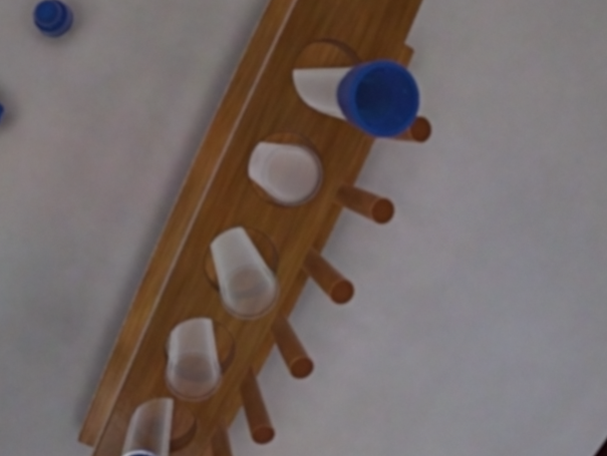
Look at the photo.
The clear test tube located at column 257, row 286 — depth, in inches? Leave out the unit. 5.2
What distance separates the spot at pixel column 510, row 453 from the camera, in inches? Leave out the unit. 12.0
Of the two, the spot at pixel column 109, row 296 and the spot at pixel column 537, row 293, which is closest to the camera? spot at pixel column 109, row 296
